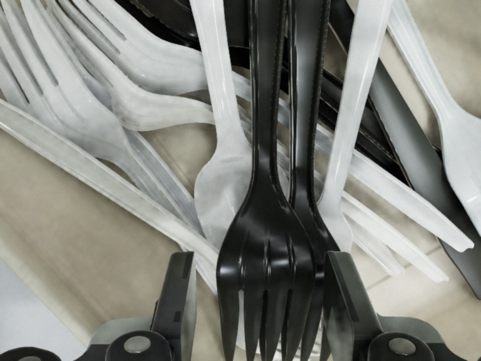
* **the white plastic fork at [82, 111] depth:** 14.2 cm.
* **the white plastic fork at [82, 111] left or right of hand:** Left.
* **the spot at pixel [473, 68] from gripper fingertips:** 8.7 cm.
* **the spot at pixel [370, 123] left or right of hand:** Right.
* **finger-to-spot at pixel [74, 121] gap:** 6.7 cm.
